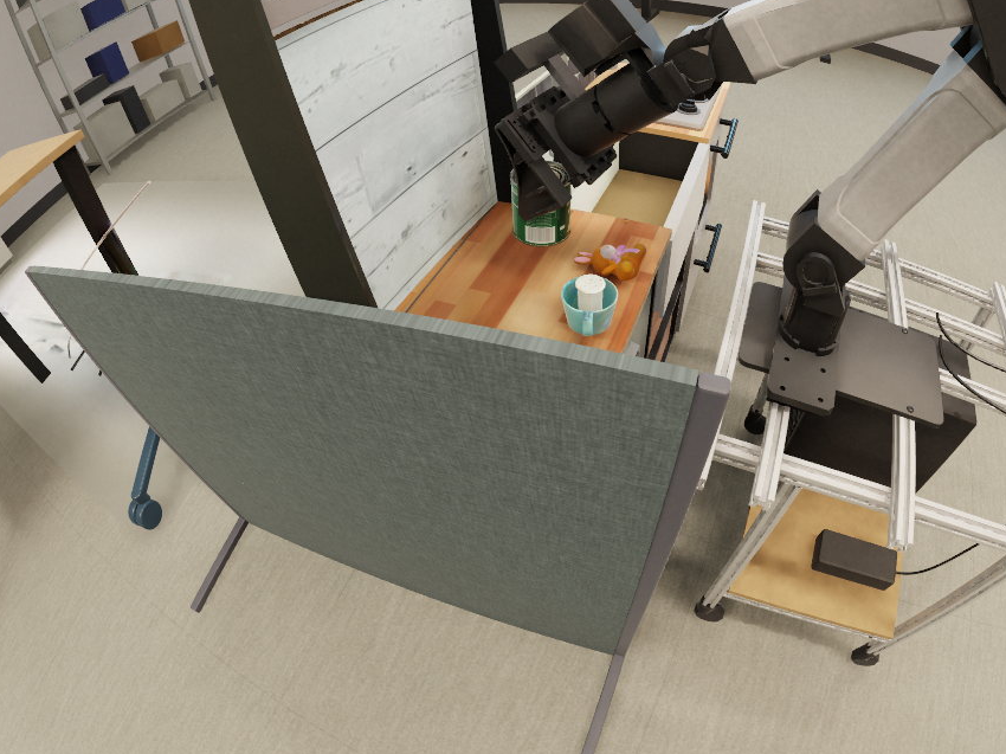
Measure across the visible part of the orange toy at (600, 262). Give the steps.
Actual size ≈ 7.7 cm
Edge pixels: (576, 262), (641, 262)
Apparent size = 641 - 576 = 65 px
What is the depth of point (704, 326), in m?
1.284
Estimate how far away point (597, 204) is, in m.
0.890
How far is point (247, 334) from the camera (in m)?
0.412
